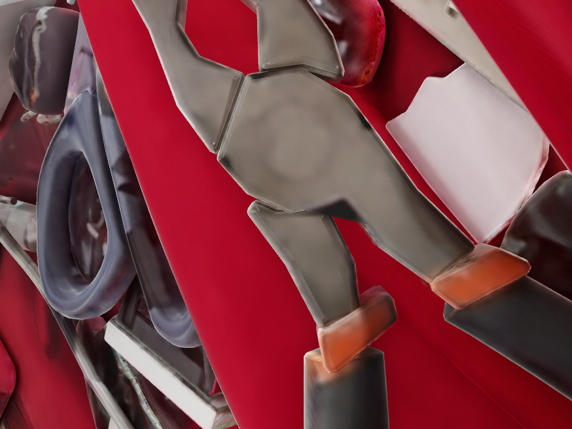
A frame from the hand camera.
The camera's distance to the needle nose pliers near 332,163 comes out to 99 millimeters.
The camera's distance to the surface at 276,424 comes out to 148 millimeters.
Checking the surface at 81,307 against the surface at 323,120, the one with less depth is the surface at 323,120.
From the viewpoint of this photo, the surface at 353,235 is 142 millimeters away.
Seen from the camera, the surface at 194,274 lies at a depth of 151 millimeters.
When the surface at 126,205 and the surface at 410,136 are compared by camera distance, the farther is the surface at 126,205.
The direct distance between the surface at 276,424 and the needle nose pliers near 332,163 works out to 66 millimeters.
